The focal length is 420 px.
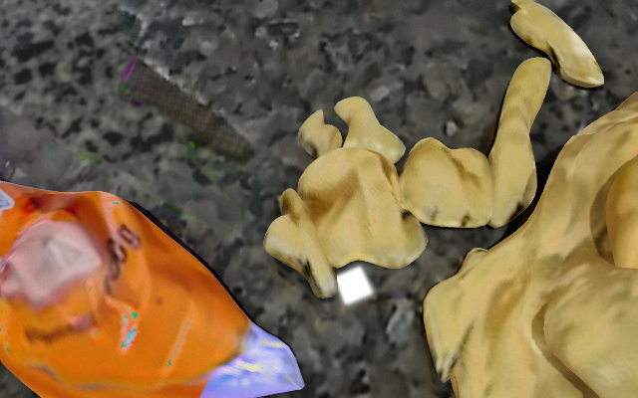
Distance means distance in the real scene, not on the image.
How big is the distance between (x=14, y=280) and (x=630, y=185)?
6.86 inches

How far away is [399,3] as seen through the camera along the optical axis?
0.175 metres

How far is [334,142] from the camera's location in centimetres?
15.9

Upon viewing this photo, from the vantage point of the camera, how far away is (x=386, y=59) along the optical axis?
171 millimetres

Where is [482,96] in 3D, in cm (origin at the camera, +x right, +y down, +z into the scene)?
(6.4, -4.0, 16.4)

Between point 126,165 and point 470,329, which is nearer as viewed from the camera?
point 470,329

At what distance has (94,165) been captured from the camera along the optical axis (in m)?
0.172

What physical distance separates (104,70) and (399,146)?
0.129 m

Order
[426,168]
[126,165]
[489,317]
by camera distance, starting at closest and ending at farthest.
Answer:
[489,317]
[426,168]
[126,165]

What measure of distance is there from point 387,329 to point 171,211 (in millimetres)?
93

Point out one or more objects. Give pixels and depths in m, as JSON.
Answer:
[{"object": "dough trimming", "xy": [519, 166], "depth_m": 0.146}, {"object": "small yellow dough scrap", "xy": [544, 25], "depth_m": 0.159}]

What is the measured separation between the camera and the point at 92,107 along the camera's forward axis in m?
0.178

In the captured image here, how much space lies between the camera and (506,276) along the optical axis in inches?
5.01

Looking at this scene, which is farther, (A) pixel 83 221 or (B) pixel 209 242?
(B) pixel 209 242

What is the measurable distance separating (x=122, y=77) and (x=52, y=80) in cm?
3.1

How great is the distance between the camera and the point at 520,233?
13.1cm

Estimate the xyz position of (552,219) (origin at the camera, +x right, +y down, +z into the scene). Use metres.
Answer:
(0.066, 0.006, 0.120)

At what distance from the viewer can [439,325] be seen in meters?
0.141
